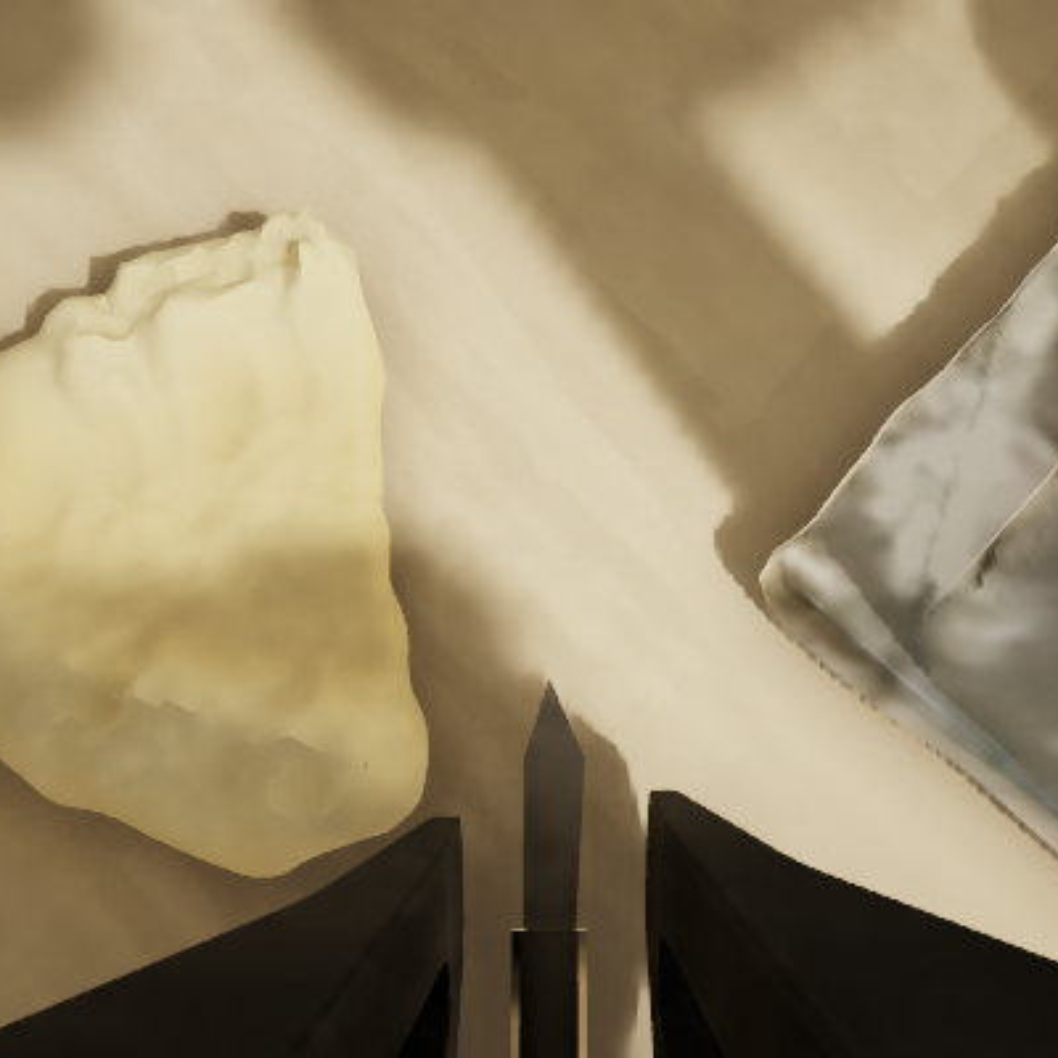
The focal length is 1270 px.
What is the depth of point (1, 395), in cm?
12.5
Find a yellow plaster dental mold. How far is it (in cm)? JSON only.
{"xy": [14, 551], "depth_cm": 12.8}
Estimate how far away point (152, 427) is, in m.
0.129
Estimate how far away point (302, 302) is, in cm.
12.5
